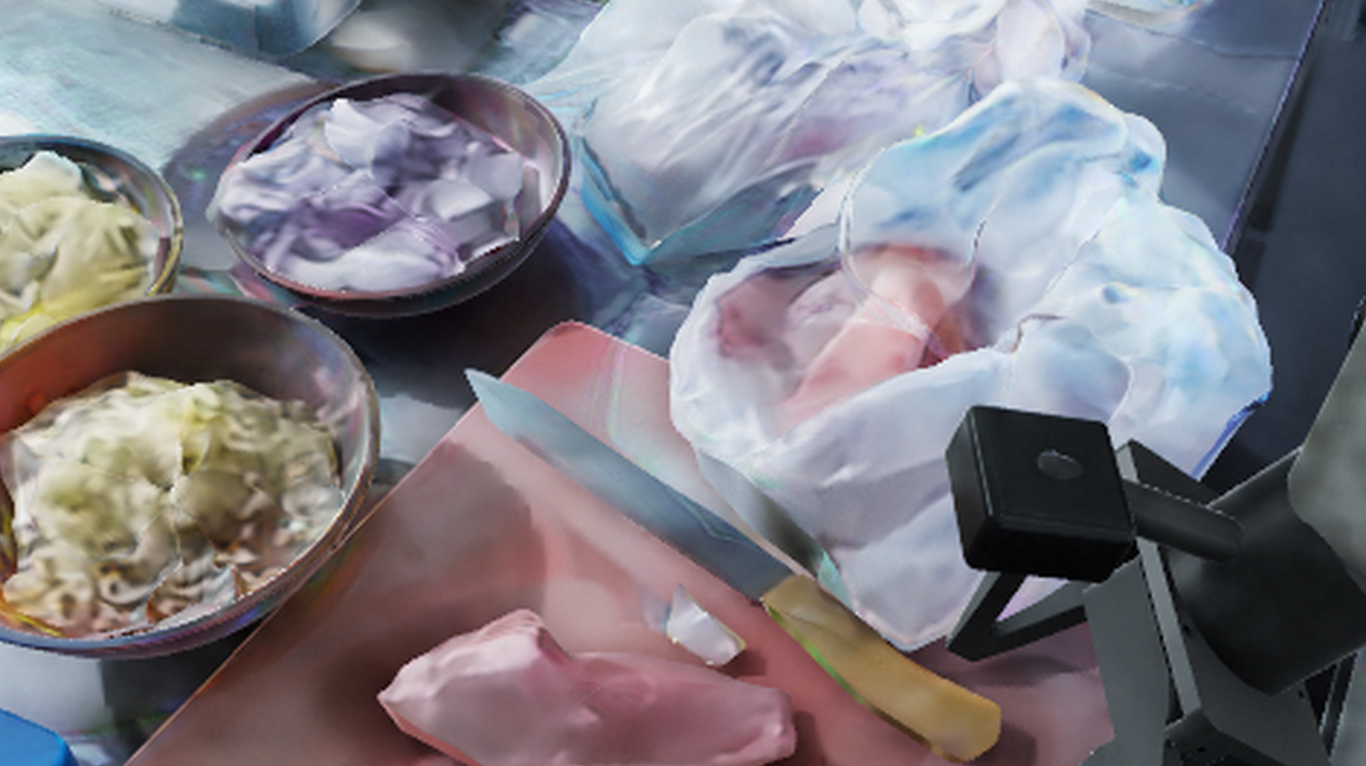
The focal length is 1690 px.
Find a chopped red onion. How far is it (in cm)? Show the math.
Pixel: (395, 161)
Opposite edges: (211, 224), (521, 165)
Apparent size = √((521 − 211)² + (224 − 165)²) = 316 px
Real size ≈ 14.8 cm
Depth = focal length × real size ÷ apparent size = 1690 × 14.8 ÷ 316 = 79.2 cm
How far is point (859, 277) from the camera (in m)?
0.742
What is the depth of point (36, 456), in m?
0.672
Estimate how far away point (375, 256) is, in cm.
77.9
